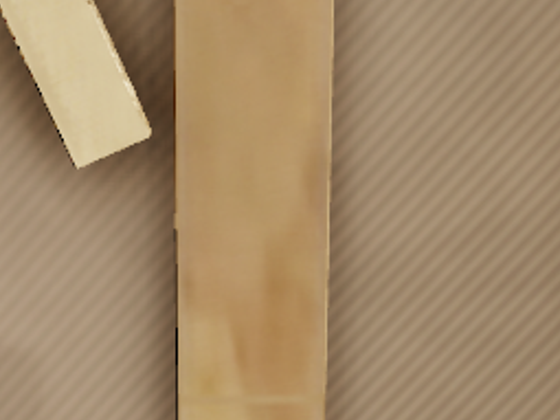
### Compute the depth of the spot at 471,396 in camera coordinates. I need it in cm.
14.7 centimeters.

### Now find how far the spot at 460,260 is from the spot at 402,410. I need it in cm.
2.1 centimeters.

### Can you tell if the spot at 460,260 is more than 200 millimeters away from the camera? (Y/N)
N.

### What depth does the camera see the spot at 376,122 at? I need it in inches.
5.4 inches.

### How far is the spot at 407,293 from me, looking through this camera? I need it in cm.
14.3 centimeters.

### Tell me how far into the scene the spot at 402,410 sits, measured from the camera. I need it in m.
0.146 meters.

